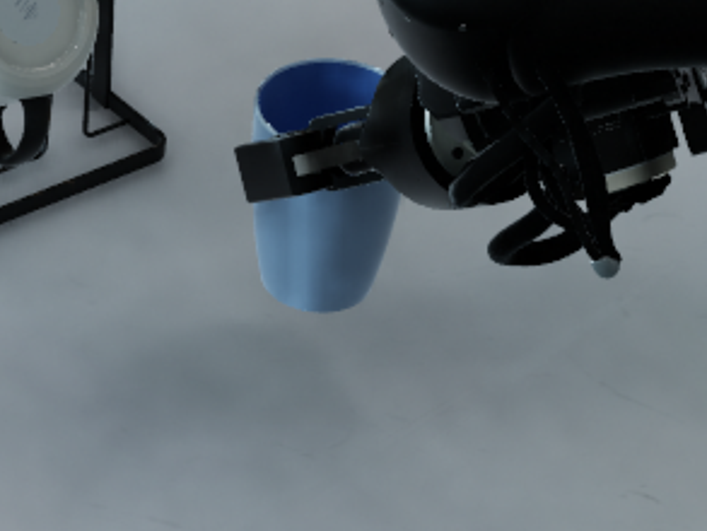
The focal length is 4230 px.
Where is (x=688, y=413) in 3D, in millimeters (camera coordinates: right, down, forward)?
(165, 73, 2090)

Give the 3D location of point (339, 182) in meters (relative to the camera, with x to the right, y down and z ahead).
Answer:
(-0.007, -0.038, 1.942)

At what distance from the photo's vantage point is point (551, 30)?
4.957 feet

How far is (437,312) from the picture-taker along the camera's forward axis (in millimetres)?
2133

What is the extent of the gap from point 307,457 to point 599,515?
143 mm

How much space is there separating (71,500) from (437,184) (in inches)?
10.37

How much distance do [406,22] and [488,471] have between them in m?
0.549

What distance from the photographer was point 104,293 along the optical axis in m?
2.121

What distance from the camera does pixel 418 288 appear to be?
2147 millimetres

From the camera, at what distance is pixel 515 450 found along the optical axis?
2056 mm

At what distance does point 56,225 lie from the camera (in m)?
2.160

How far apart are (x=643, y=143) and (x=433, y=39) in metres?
0.247

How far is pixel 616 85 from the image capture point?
5.480 feet

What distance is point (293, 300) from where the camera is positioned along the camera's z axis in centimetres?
204.2

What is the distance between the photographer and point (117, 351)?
2.087m

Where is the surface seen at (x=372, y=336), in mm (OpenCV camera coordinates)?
(10, 36, 2114)
